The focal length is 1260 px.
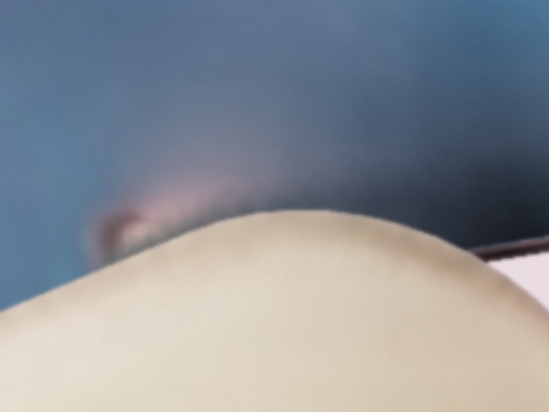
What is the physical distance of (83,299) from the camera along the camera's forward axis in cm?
8.2

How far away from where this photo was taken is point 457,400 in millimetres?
79

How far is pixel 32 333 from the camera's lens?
79 mm

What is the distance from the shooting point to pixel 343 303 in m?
0.08

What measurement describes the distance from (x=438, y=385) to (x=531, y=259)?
8.3cm

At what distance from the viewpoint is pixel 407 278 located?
8.5 cm

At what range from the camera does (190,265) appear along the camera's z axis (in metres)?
0.08

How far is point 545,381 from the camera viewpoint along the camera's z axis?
8.0 centimetres

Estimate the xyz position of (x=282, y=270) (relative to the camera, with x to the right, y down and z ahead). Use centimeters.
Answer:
(0.0, 0.4, 8.4)

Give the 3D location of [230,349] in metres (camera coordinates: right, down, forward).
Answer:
(-0.003, 0.009, 0.079)

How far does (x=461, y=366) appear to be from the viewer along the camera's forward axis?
0.264ft

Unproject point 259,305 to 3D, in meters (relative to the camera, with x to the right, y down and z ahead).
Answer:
(-0.001, 0.006, 0.082)

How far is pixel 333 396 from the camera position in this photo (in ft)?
0.26
